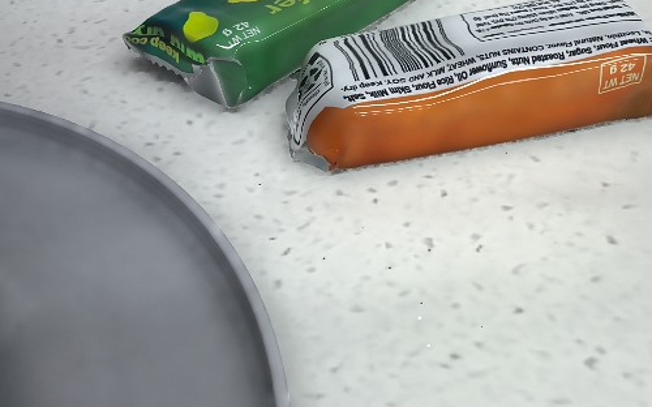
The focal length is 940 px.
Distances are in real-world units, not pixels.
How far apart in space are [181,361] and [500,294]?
7.9 cm

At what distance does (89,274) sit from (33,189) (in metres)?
0.037

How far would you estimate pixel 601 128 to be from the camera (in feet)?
0.911

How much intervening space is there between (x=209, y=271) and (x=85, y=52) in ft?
0.415

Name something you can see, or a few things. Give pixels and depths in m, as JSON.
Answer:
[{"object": "orange snack bar", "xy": [446, 88], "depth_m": 0.258}]

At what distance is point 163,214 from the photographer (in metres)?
0.242

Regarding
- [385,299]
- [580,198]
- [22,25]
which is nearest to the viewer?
[385,299]

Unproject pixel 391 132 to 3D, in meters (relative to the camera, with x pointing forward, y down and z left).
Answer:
(0.259, -0.020, -0.018)

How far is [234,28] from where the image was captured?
0.283 metres

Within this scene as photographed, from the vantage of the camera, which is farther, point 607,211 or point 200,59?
point 200,59

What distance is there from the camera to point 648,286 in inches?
9.08

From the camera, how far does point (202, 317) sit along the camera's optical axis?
0.220 metres

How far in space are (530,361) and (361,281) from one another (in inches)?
1.84

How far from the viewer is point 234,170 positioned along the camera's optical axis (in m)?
0.270

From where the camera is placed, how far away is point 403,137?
0.261m

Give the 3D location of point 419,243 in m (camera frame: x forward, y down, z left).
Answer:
(0.245, 0.010, -0.024)

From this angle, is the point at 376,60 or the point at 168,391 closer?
the point at 168,391

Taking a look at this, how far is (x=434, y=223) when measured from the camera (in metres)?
0.250
